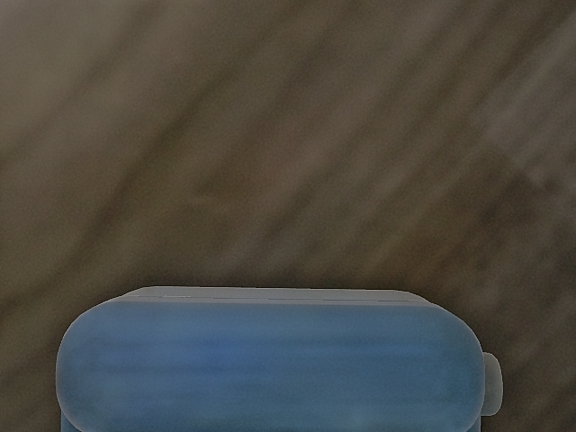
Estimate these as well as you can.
**What distance separates point <239, 388> from the camera?**
Around 2.9 inches.

**Of point <248, 332> and point <121, 91>, which one is farther from the camera?**
Point <121, 91>.

**How much distance separates the camera from point <267, 55>?**
Around 4.1 inches.

**In this image, is point <345, 302> over 7 inches away from the camera?**
No.

